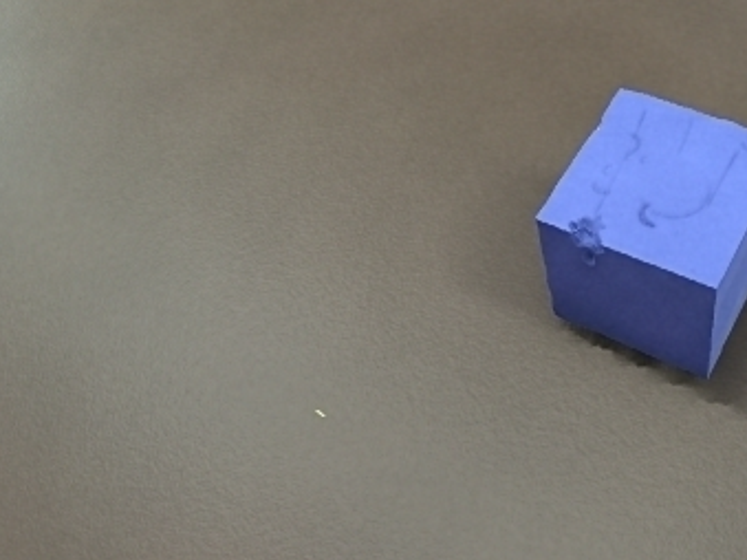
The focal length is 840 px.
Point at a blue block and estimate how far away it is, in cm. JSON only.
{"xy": [655, 225], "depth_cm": 23.6}
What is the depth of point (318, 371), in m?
0.294
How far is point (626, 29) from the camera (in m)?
0.375
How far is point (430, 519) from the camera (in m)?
0.252
